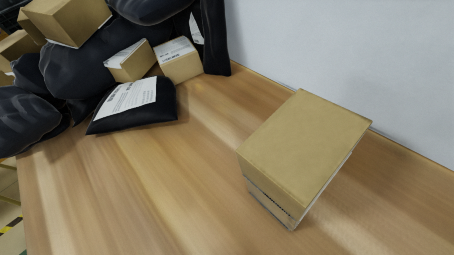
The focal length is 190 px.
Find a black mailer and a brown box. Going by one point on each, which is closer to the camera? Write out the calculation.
Black mailer: at (142, 99), depth: about 45.2 cm
Brown box: at (282, 142), depth: about 21.2 cm
Compare the depths: 21.2 < 45.2
Closer to the camera: brown box
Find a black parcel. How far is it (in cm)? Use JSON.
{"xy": [219, 54], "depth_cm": 45.7}
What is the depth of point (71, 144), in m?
0.475
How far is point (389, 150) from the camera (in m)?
0.324
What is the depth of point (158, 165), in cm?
39.2
